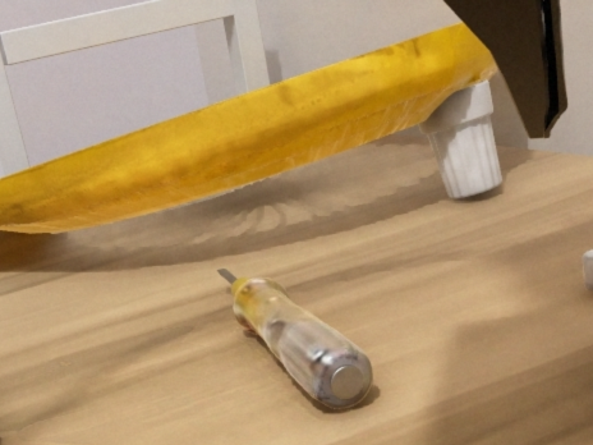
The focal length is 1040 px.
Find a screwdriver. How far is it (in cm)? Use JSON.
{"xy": [292, 325], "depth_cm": 25.3}
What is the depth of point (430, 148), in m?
0.493
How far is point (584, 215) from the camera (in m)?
0.344
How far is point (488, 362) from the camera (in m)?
0.246
